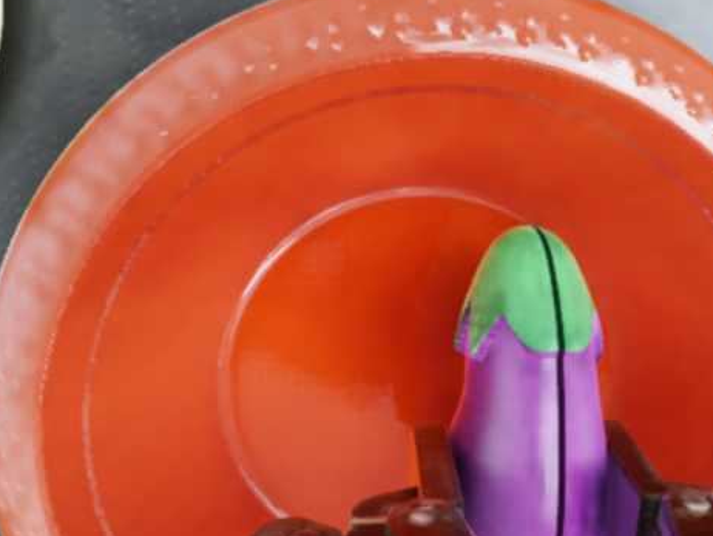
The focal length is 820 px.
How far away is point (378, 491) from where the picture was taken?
19.5cm

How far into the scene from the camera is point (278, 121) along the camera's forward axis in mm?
138

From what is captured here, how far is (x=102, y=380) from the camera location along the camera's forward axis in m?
0.152

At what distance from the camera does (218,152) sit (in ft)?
0.452

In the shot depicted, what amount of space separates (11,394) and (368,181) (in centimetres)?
8.6

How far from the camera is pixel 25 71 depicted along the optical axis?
6.93 inches

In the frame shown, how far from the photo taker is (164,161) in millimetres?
128

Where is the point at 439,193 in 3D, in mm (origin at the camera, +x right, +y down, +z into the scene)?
(18, -17, 180)

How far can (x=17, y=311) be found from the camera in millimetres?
134

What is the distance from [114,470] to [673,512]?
0.356ft

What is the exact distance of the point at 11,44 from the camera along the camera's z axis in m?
0.175

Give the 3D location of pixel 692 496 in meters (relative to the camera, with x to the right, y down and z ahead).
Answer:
(0.056, 0.037, 0.123)

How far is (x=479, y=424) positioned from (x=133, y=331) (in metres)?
0.070

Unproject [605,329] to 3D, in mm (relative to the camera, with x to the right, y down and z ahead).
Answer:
(59, 14, 187)

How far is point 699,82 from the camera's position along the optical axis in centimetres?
12.7
